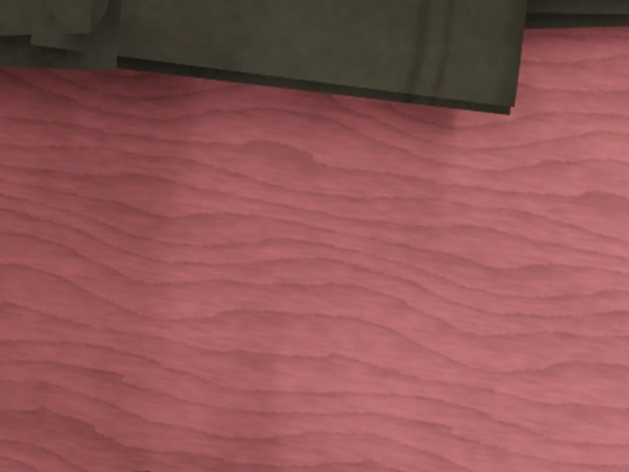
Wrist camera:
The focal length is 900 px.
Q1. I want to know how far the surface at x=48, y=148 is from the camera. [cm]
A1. 17.0

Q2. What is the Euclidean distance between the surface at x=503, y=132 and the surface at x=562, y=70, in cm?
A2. 1.6

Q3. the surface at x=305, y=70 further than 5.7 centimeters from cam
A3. Yep

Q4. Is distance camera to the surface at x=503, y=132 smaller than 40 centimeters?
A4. Yep

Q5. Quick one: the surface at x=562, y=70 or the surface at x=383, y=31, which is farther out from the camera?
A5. surface at x=562, y=70

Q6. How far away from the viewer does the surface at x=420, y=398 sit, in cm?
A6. 17.4

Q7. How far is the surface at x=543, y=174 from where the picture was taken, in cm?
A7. 17.2

